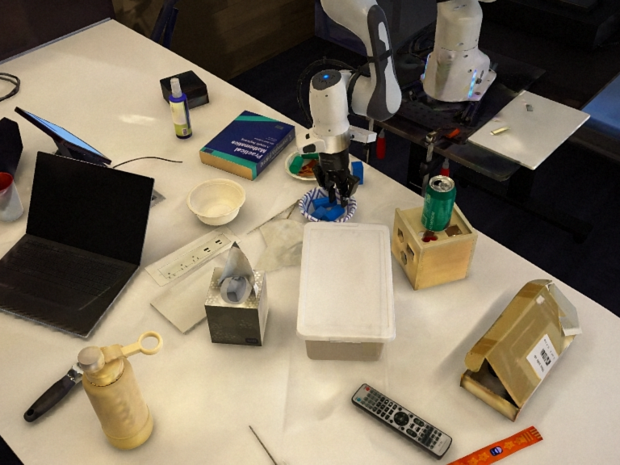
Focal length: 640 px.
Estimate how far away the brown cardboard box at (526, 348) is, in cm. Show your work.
True size ~ 15.0 cm
Edges: (493, 323), (552, 368)
Size in pixels = sqrt((552 - 493)**2 + (368 - 323)**2) = 74 px
Depth = focal length * true size / size in pixels = 640 * 15.0 / 74 = 129.7 cm
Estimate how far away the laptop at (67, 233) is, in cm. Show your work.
True size ~ 40.8 cm
Edges: (38, 322), (92, 163)
Size in pixels = sqrt((92 - 38)**2 + (322 - 163)**2) = 168 px
Depth = focal length * true size / size in pixels = 640 * 40.8 / 168 = 155.4 cm
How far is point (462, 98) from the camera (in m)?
1.710
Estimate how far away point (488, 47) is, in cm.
200.6
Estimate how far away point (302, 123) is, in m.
3.313
